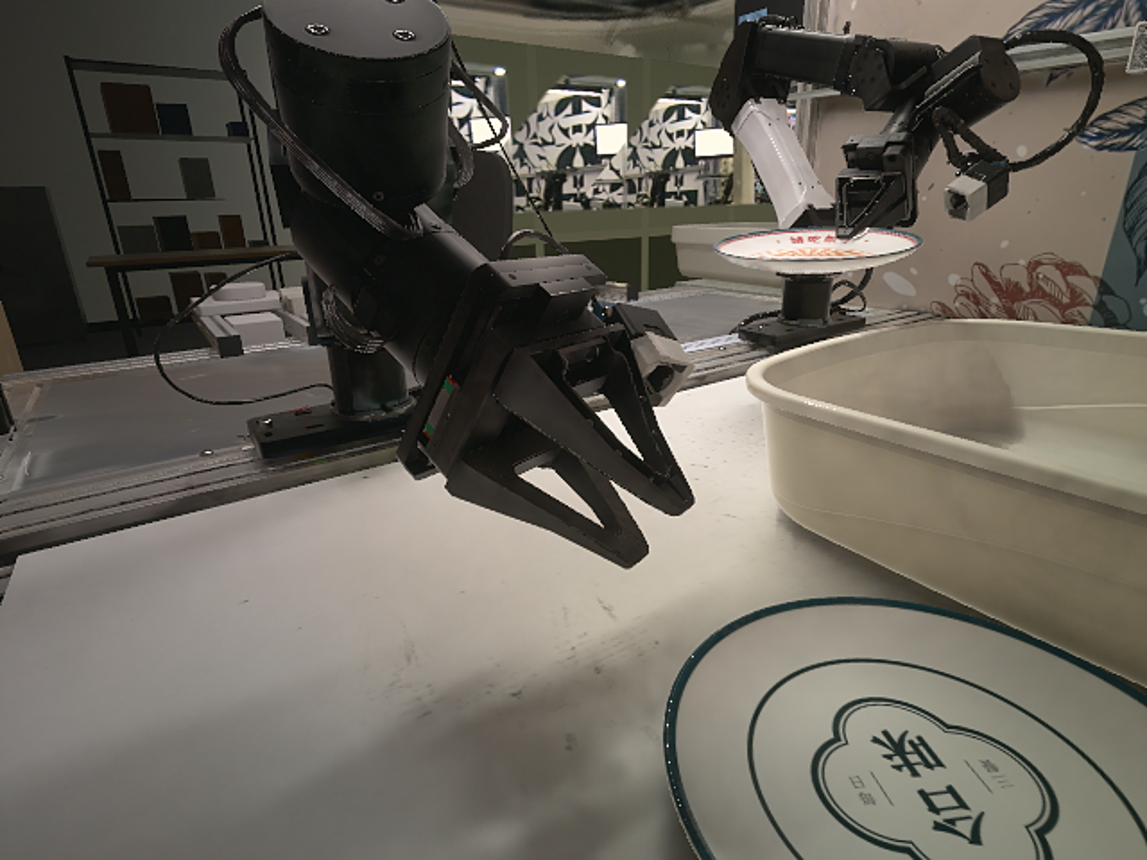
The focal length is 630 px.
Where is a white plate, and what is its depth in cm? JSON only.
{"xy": [753, 253], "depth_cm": 62.1}
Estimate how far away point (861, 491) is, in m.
0.322
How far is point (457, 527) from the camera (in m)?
0.399
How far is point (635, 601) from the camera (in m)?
0.321
